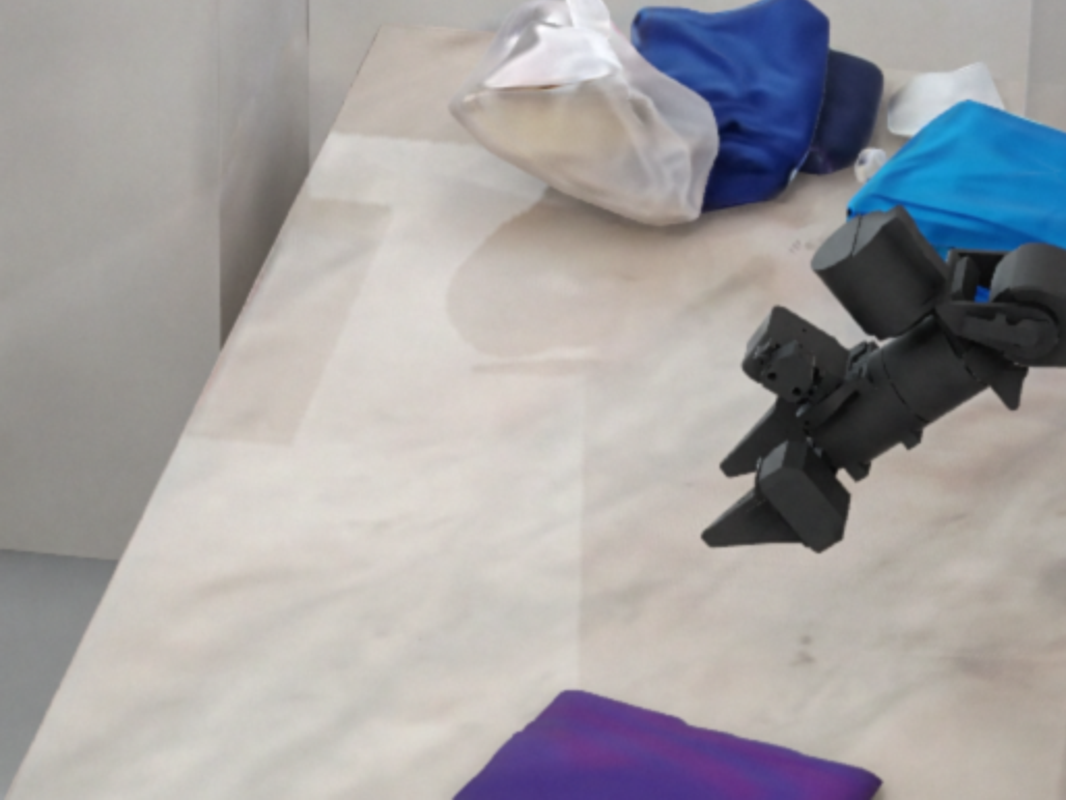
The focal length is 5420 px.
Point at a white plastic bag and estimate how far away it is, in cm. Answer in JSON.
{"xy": [552, 88], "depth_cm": 433.7}
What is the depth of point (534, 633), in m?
3.81
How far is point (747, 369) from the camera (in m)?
3.35
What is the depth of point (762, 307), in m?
4.26
